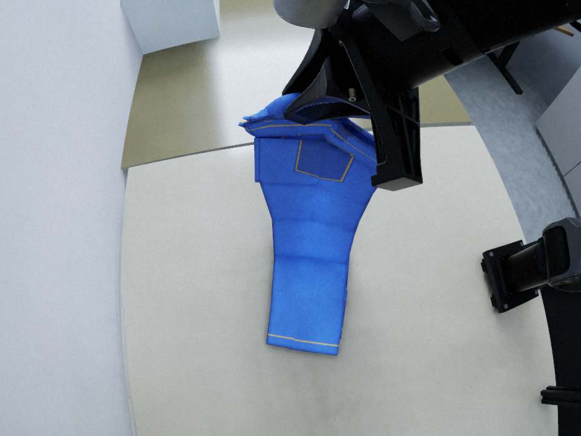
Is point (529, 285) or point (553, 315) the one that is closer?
point (529, 285)

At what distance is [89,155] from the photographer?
1.522 feet

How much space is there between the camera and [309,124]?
25.7cm

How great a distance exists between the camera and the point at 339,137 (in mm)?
269

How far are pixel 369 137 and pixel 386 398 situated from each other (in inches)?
16.63

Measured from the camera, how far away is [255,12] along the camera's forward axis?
840 millimetres

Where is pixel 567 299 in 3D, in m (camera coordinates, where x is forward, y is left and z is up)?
(0.474, -0.653, -0.192)

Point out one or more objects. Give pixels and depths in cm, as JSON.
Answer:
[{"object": "blue trousers", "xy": [334, 158], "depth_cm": 33.0}]

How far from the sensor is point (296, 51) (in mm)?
743

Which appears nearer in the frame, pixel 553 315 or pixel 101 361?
pixel 101 361

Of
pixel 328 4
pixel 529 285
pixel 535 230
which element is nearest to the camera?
pixel 328 4

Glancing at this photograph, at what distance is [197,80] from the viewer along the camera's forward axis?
0.699 metres

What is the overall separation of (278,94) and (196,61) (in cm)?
28.2

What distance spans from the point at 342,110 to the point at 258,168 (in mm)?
180

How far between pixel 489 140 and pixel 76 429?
7.155 feet

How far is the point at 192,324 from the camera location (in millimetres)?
469

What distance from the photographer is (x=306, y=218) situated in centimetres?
45.6

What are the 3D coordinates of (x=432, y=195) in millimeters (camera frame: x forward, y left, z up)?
(567, -292, 45)
